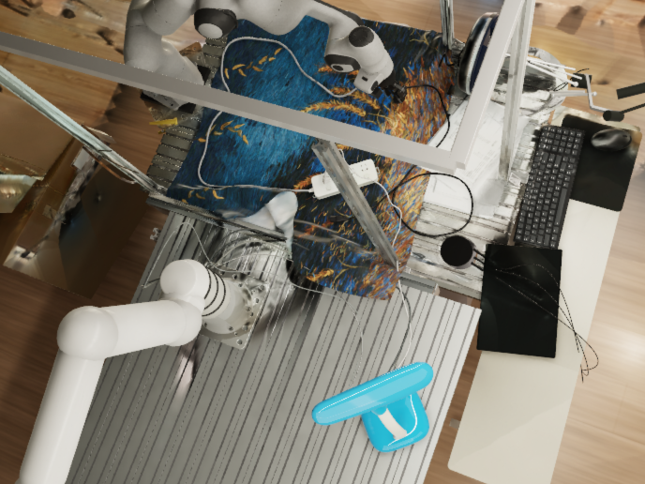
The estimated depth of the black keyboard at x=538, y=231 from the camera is 2.25 meters.
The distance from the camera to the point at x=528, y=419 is 2.13 meters.
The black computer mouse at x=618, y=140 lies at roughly 2.25 meters from the camera.
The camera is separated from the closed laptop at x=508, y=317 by 2.19 meters.
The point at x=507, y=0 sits 1.30 meters from the camera.
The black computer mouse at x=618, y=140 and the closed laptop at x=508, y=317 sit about 0.63 meters from each other.
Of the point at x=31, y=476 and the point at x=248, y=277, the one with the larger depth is the point at x=248, y=277.
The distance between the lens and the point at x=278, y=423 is 2.19 meters.
